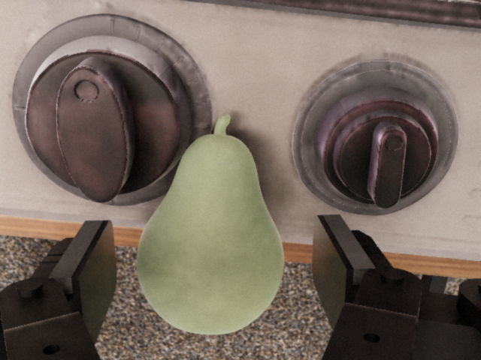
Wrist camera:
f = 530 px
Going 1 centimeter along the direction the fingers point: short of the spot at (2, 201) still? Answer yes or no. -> yes
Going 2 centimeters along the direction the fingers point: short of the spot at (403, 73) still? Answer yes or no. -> no
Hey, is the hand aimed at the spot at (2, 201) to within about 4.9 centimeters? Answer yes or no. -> no
